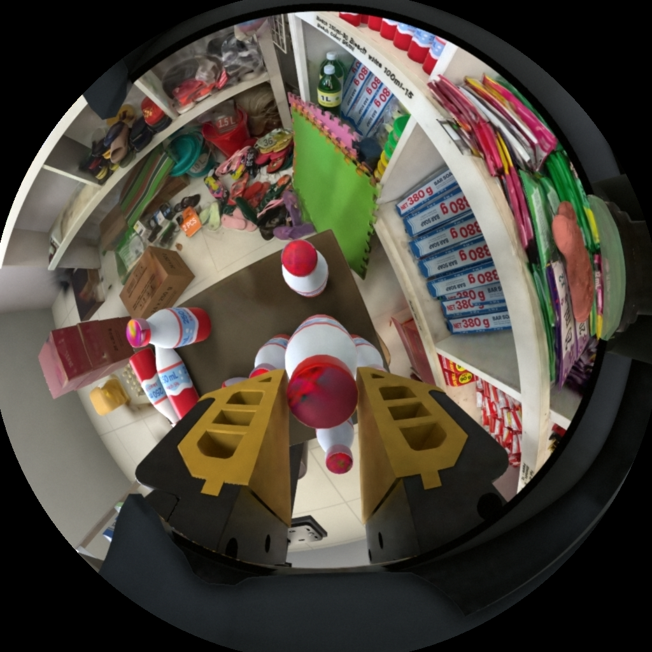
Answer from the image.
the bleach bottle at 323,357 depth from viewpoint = 9 cm
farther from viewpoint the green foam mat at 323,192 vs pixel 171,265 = pixel 171,265
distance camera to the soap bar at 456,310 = 68 cm
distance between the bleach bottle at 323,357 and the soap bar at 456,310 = 73 cm
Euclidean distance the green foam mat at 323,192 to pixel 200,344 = 83 cm
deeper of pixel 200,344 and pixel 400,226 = pixel 400,226
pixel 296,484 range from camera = 53 cm
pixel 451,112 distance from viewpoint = 17 cm
